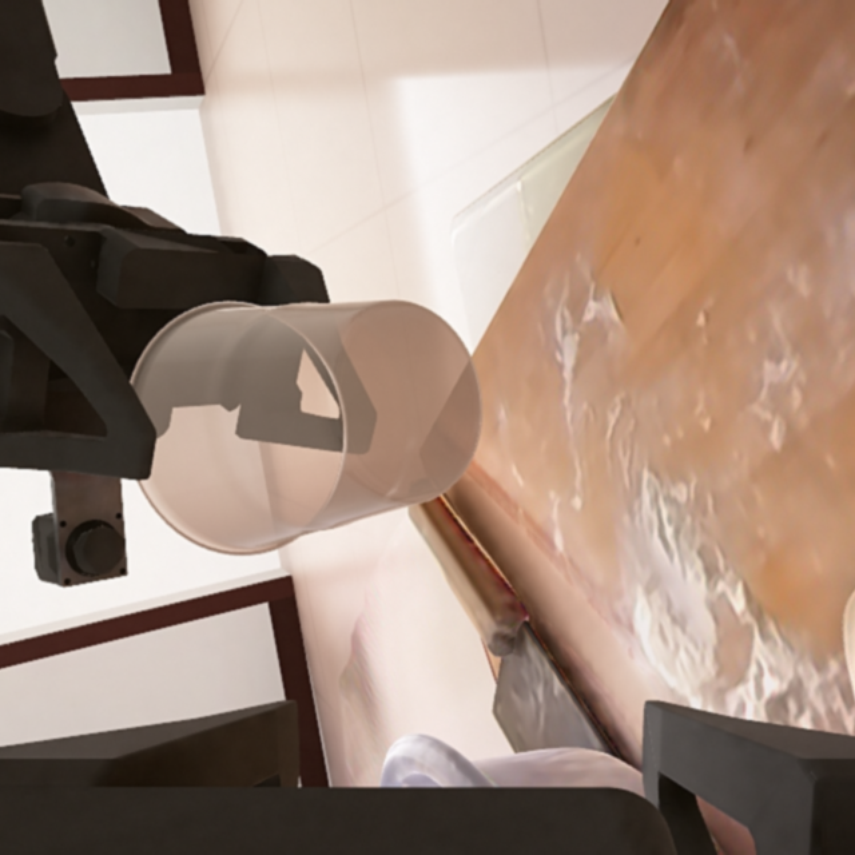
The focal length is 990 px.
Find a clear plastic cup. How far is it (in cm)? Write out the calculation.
Location: (266, 425)
Endpoints: (304, 303), (308, 534)
Span in the image = √((308 − 304)² + (534 − 303)²) = 231 px
Physical span ≈ 5.9 cm
Depth = focal length × physical span / span in the image = 990 × 5.9 / 231 = 25.3 cm
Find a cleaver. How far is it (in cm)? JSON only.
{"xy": [527, 668], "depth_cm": 51.1}
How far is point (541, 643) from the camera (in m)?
0.49
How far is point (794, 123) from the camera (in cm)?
28.2
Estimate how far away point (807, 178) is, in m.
0.28
